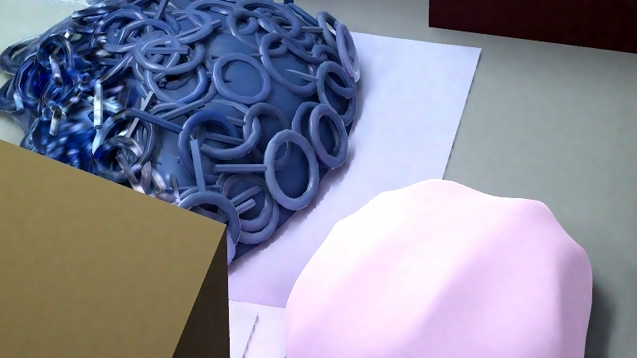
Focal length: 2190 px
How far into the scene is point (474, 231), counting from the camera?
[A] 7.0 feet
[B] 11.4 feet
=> A
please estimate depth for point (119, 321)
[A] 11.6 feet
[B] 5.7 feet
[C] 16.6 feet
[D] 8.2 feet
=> B
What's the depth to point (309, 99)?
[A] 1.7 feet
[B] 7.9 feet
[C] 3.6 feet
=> B
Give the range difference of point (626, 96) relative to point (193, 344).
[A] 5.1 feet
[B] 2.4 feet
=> B
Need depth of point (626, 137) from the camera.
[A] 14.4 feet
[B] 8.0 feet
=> B
